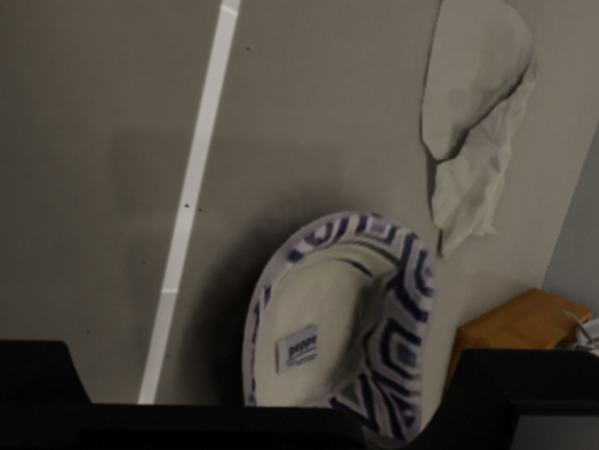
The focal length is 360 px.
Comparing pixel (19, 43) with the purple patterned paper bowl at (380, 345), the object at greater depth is the purple patterned paper bowl at (380, 345).
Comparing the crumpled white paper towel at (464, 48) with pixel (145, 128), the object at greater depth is the crumpled white paper towel at (464, 48).
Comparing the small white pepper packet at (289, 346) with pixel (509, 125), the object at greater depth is pixel (509, 125).
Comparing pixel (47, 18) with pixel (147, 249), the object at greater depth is pixel (147, 249).
